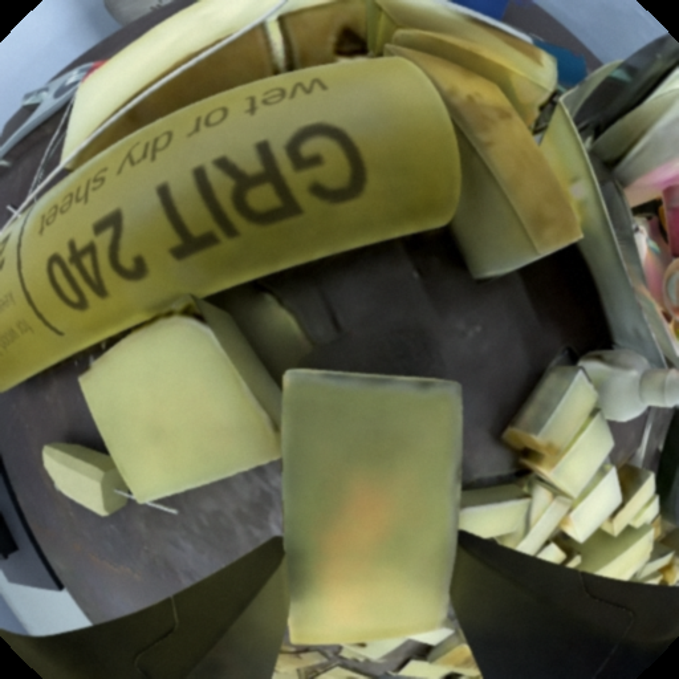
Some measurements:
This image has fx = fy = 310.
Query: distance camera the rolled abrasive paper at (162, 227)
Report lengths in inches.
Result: Roughly 2.7 in from the viewpoint.
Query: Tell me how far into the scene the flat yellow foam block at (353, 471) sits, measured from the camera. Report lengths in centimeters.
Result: Estimated at 5.2 cm.
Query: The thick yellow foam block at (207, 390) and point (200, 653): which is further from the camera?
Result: The thick yellow foam block at (207, 390) is the more distant one.
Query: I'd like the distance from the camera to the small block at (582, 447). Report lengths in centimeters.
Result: Its depth is about 9.5 cm.
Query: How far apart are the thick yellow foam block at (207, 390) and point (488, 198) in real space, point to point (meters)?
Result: It comes to 0.109 m.
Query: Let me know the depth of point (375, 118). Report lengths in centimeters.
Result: Estimated at 6.6 cm.
